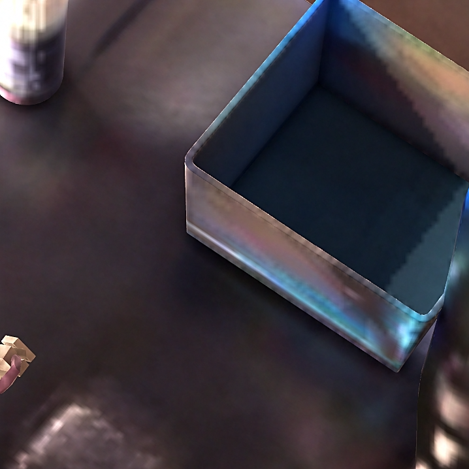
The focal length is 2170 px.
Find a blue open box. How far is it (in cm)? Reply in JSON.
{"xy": [349, 118], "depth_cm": 169.4}
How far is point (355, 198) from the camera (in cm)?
166.3
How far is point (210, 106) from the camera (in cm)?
168.1
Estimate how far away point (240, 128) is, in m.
1.596
